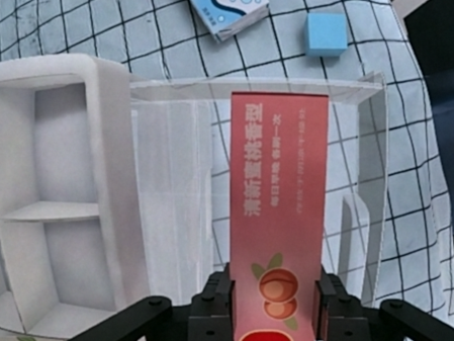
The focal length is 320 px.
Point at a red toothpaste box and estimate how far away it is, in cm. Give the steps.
Location: (266, 299)
Edge pixels: (229, 221), (323, 223)
Size in pixels = √((323 − 229)² + (223 − 221)²) = 94 px
Actual size ≈ 3.7 cm
Depth = focal length × actual size / size in pixels = 320 × 3.7 / 94 = 12.6 cm
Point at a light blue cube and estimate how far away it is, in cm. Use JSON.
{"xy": [325, 39], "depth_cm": 27.0}
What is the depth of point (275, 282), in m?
0.13
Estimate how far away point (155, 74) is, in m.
0.30
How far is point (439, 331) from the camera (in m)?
0.09
